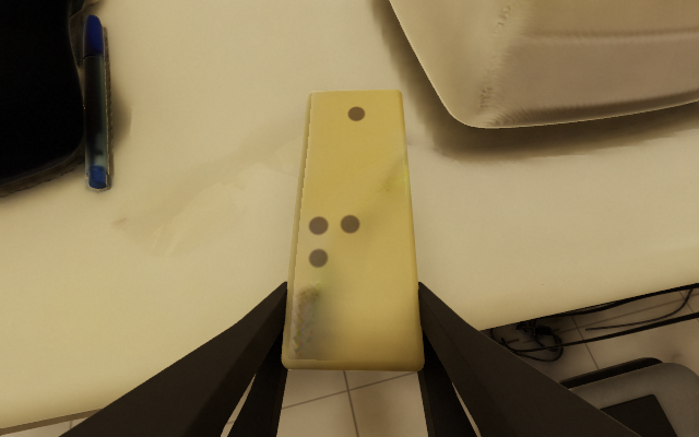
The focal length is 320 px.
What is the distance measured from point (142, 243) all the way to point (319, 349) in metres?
0.130

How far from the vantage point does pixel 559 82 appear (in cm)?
13.7

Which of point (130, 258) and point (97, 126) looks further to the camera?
point (97, 126)

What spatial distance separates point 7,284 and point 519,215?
0.270m

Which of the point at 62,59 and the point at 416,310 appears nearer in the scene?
the point at 416,310

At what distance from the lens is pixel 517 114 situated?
0.153 m

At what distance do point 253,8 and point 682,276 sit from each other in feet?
1.057

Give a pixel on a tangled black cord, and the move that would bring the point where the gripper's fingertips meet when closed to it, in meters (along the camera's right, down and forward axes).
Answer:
(537,330), offset (0.526, 0.285, 0.786)

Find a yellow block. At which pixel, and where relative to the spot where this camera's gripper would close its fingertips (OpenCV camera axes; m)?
(344, 272), offset (-0.003, -0.010, -0.012)

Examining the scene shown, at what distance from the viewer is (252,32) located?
23.9 centimetres

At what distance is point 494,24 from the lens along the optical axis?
117 mm

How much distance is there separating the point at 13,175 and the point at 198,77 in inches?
4.65

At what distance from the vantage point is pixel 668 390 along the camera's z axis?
0.692 metres

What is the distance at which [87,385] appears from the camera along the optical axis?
5.77 inches

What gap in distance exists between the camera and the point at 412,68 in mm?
221

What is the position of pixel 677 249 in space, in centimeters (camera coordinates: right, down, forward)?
(16.9, 1.6, 16.6)

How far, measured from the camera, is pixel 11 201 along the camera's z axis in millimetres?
185

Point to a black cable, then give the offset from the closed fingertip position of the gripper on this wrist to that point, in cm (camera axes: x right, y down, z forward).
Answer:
(656, 325), offset (43.9, 12.5, 34.6)

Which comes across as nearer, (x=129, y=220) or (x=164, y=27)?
(x=129, y=220)

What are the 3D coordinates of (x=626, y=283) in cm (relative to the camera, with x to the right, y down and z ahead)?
(13.9, 3.3, 16.2)

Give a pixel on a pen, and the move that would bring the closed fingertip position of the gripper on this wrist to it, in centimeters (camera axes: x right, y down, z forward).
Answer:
(95, 172), offset (-14.4, -5.4, 6.4)
